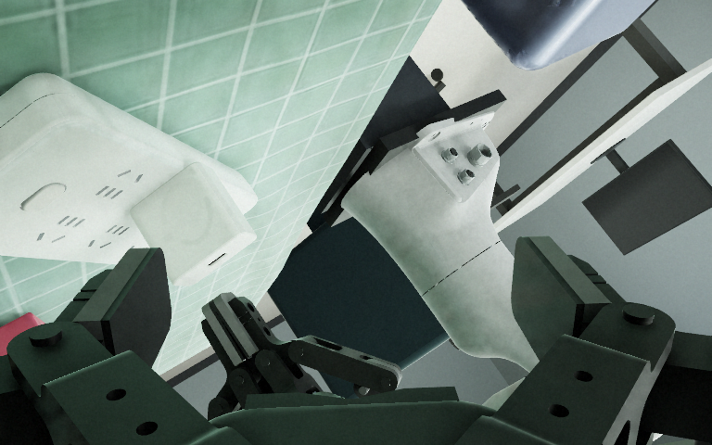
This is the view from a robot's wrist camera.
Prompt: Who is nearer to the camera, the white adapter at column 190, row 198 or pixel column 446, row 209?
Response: the white adapter at column 190, row 198

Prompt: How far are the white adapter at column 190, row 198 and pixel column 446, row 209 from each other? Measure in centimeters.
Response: 35.6 cm

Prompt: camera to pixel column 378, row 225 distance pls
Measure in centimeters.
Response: 66.7 cm

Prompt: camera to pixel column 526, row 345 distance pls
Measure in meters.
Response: 0.604 m

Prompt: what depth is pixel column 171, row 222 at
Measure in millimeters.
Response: 332 mm

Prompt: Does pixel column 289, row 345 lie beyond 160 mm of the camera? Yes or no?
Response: yes

